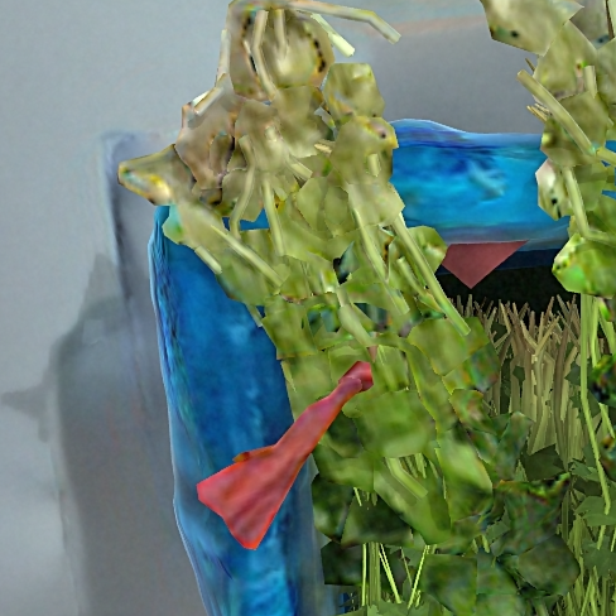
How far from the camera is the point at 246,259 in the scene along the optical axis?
1.629 ft

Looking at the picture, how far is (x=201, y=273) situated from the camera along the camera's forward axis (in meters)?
0.510

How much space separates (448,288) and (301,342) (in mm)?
196

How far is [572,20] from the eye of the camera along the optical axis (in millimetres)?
514

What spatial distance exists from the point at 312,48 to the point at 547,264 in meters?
0.269

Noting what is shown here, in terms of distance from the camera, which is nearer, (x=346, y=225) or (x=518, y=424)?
(x=346, y=225)

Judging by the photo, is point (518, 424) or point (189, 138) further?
point (518, 424)

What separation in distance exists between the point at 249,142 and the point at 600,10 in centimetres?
14.4

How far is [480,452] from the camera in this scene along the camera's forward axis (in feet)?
1.701

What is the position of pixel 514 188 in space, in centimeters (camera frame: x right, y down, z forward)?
(7.7, -4.5, 49.6)

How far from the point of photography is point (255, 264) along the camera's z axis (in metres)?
0.496

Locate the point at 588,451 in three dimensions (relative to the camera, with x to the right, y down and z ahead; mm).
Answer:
(121, 62, 559)

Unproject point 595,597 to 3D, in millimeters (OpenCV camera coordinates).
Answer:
(134, 135, 599)

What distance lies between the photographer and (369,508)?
1.827 feet

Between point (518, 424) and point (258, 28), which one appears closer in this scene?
point (258, 28)

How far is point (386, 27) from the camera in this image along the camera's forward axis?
48.5 cm

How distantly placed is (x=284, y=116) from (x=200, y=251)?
0.061m

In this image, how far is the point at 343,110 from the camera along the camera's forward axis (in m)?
0.481

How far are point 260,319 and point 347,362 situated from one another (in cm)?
4.0

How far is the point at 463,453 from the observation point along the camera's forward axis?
20.51 inches

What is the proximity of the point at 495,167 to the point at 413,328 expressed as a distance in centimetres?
6.8
